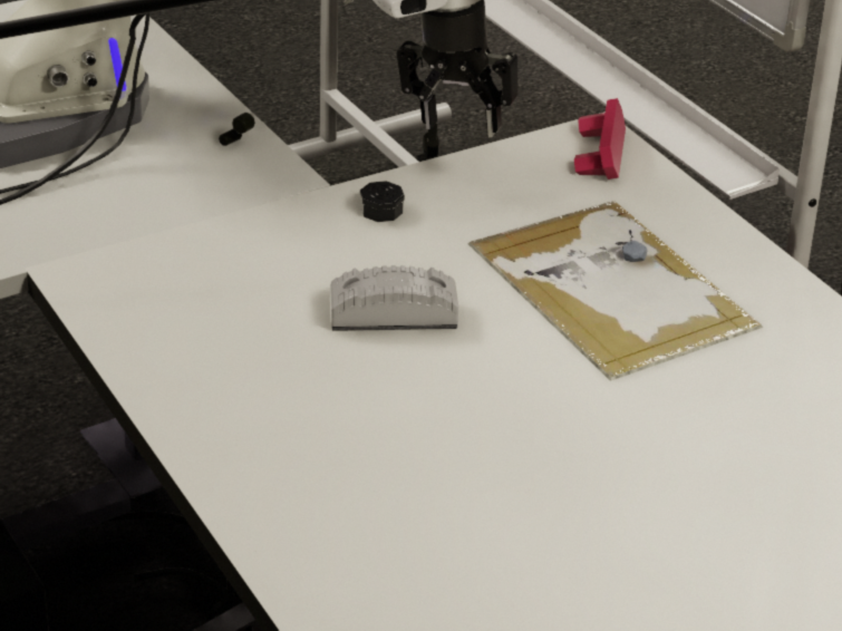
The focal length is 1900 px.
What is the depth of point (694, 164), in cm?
254.2
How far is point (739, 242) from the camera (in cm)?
228.7
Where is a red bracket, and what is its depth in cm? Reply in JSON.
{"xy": [586, 164], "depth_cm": 238.2}
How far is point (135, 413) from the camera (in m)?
1.932
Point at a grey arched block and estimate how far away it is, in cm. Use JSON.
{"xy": [389, 289], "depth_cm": 206.2}
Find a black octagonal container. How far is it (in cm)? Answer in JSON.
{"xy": [388, 197], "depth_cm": 226.1}
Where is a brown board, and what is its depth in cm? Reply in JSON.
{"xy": [639, 317], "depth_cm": 213.3}
